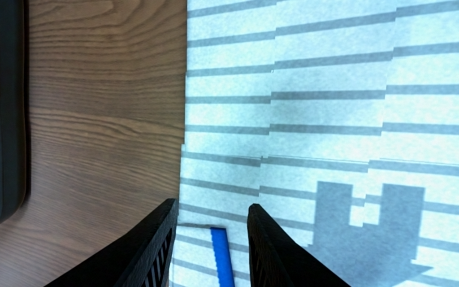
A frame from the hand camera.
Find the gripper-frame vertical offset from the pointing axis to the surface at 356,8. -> The up/down offset of the surface at 356,8 from the tool axis, in the gripper frame, is 0.097 m up.
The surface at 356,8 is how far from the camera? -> The depth of the surface at 356,8 is 0.145 m.
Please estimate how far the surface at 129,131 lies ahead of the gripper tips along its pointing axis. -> The approach-axis offset between the TCP and the surface at 129,131 is 0.131 m.
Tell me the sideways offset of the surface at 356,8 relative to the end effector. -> The sideways correction needed to align the end effector with the surface at 356,8 is 0.101 m to the right.
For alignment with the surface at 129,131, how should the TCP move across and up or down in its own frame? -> Aligning the claw with the surface at 129,131 in the gripper frame takes 0.096 m to the left and 0.010 m down.
